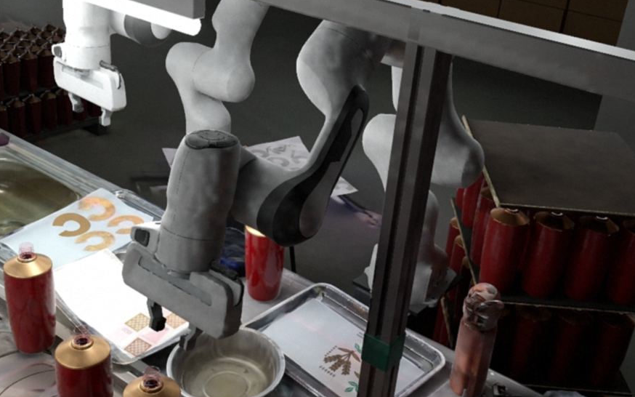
Question: Checking: how far is the steel tray at (322, 294) from my camera right now, in cm?
Answer: 159.9 centimeters

Question: quick check: the red bottle at (87, 364) or the water bottle at (475, 342) closer to cam?
Answer: The red bottle

Question: Need depth of the spot at pixel (265, 161) from the camera. I need it in cm.
Answer: 104.1 centimeters

Question: what depth is the spot at pixel (296, 170) at
I need it in cm.
Answer: 101.3 centimeters

